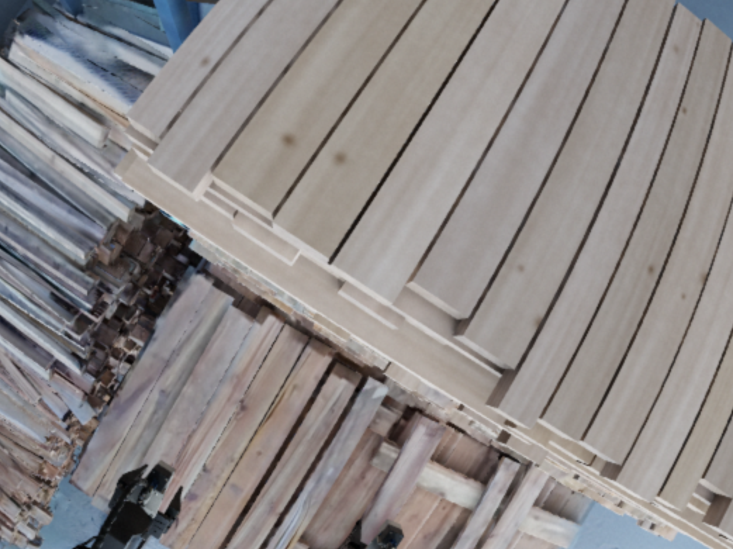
> What is the distance between the camera and the wooden slat seen at (414,452)? [cm] Tell me briefly.
The wooden slat seen at (414,452) sits about 103.1 cm away.
> Estimate depth: the spot at pixel (317,48). [cm] Tell me briefly.
The camera is 48.2 cm from the spot at pixel (317,48).
> How far from the wooden slat seen at (414,452) is the spot at pixel (690,385)? [cm] Tell me briefly.
Approximately 62.4 cm.
> Could you check which is nearer to the camera, the spot at pixel (481,308) or the spot at pixel (536,521)? Tell me briefly.
The spot at pixel (481,308) sits closer.
> between the spot at pixel (345,321) and the spot at pixel (59,20) which is further from camera
Tell me briefly.
The spot at pixel (59,20), it's more distant.
